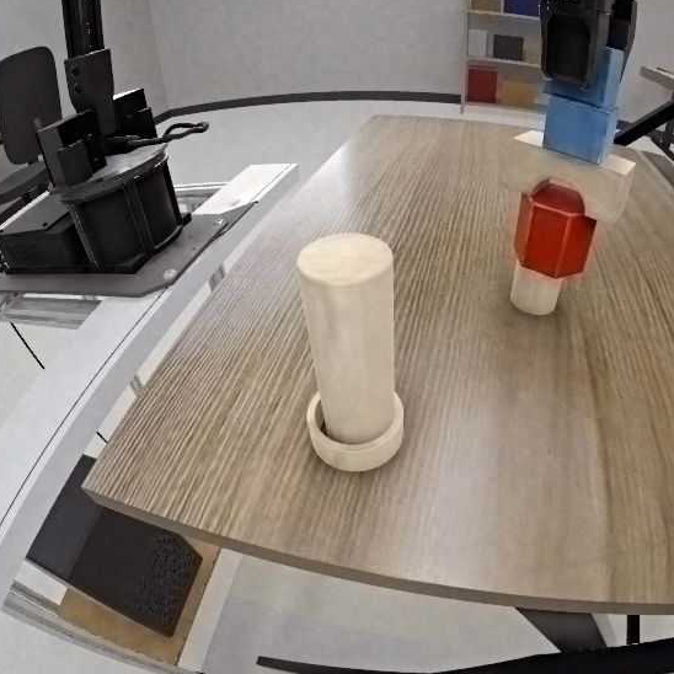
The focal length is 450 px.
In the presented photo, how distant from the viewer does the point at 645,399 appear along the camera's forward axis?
18.8 cm

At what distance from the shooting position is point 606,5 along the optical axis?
0.117m

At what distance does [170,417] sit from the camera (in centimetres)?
21.1

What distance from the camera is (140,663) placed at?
0.439m

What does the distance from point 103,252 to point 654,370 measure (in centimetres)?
38.4

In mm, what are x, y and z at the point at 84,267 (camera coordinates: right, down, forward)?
(-209, -62, 326)

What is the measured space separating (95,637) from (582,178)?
0.589 meters

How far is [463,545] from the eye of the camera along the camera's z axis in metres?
0.148

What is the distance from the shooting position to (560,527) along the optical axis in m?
0.147

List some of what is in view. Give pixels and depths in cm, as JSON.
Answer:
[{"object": "tall wooden cylinder", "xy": [356, 331], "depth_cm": 13.5}, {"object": "blue cube", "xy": [561, 129], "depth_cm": 17.4}, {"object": "red faceted block", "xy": [566, 237], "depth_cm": 20.1}, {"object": "wooden arch block", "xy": [524, 156], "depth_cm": 19.8}, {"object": "wooden ring", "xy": [385, 451], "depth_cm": 17.4}, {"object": "short cream cylinder", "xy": [543, 301], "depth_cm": 23.6}]

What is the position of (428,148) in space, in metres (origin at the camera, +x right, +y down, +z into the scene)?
(0.102, -0.224, 0.485)

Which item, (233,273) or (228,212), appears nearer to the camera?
(233,273)

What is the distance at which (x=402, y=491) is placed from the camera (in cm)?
16.9

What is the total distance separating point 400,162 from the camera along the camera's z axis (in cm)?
44.8

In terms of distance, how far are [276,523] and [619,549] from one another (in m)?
0.138

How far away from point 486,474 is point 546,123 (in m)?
0.163

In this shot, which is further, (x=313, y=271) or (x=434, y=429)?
(x=434, y=429)

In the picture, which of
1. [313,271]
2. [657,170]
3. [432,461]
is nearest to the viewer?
[313,271]
